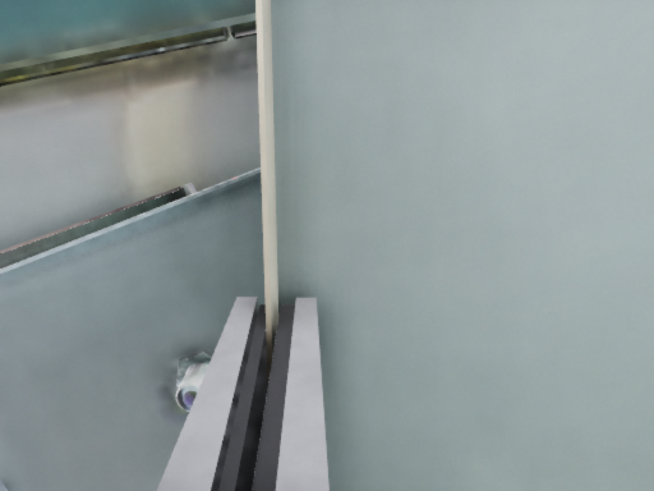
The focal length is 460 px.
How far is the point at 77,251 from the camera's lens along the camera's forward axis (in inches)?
6.23

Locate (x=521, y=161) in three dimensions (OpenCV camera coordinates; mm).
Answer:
(38, -16, 91)

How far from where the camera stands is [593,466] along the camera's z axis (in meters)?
0.106

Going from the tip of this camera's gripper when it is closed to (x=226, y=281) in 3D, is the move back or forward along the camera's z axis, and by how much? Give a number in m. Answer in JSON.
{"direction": "forward", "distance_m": 0.068}

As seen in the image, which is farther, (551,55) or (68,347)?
(68,347)

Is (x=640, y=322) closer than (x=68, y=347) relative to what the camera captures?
Yes

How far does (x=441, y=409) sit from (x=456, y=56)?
7.3 centimetres

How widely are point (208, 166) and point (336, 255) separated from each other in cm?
10.8

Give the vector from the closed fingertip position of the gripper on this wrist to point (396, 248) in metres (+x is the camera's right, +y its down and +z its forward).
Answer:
(0.024, -0.016, -0.001)

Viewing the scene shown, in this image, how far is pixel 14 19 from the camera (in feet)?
0.568

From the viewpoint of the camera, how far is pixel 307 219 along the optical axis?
0.093 m

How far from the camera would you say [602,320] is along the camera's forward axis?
98 millimetres

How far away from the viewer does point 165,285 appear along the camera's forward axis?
0.162 m

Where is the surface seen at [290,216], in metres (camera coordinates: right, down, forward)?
(-0.007, -0.006, 0.093)

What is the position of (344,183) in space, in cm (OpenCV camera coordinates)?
(0.3, -1.2, 9.1)

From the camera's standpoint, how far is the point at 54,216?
18.7cm

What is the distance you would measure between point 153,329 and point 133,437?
1.81 inches

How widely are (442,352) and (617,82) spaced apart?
0.206 ft

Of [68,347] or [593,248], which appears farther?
[68,347]

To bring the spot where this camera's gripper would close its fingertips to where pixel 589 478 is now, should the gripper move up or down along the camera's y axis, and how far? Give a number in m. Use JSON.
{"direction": "down", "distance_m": 0.037}

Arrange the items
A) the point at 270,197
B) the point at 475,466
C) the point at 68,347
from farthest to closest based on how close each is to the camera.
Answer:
the point at 68,347 > the point at 475,466 > the point at 270,197

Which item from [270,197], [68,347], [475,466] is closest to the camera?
[270,197]

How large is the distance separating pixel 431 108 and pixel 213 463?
0.071 meters

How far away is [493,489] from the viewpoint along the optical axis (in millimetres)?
107

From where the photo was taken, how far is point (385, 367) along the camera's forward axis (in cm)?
10.0

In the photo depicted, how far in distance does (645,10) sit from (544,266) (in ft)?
0.165

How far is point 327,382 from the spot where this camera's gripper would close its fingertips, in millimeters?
18
